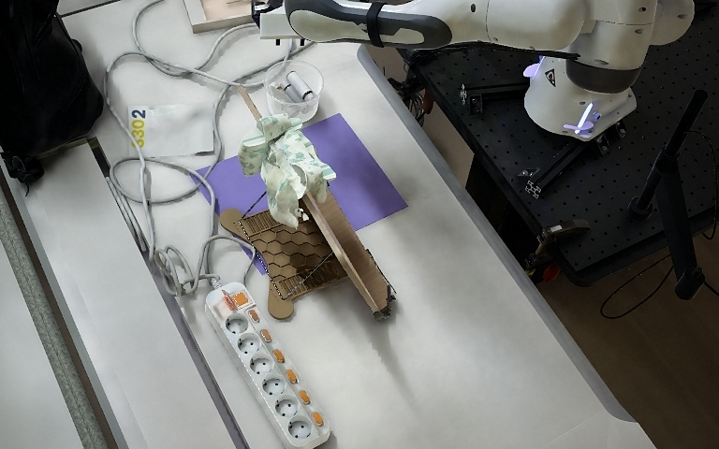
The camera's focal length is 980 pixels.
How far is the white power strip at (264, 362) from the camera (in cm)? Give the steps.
Physical size: about 7.9 cm
Endpoints: (243, 375), (285, 350)
Apparent size = sqrt((285 - 243)^2 + (375 - 350)^2) = 49 px
Depth = focal length * physical size / apparent size = 980 * 7.9 / 49 = 158.0 cm
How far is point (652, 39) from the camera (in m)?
1.386
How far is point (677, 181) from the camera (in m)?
1.671
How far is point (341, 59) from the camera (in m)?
2.061
